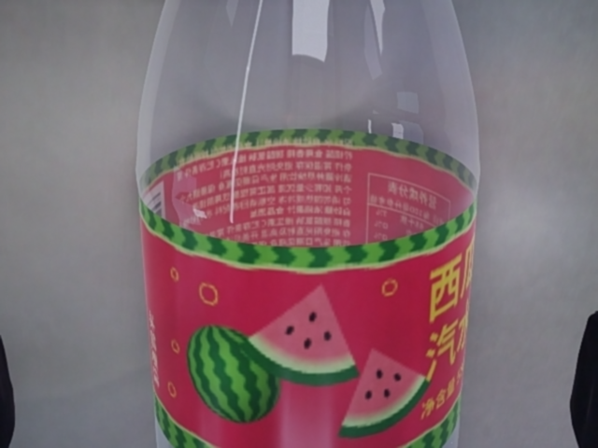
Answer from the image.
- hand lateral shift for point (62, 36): 47 mm left.
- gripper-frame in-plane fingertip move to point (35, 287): 60 mm left, then 12 mm down.
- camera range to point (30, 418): 182 mm.
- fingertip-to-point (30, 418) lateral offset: 67 mm left.
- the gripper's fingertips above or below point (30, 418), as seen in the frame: Above.
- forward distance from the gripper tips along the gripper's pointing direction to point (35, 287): 44 mm.
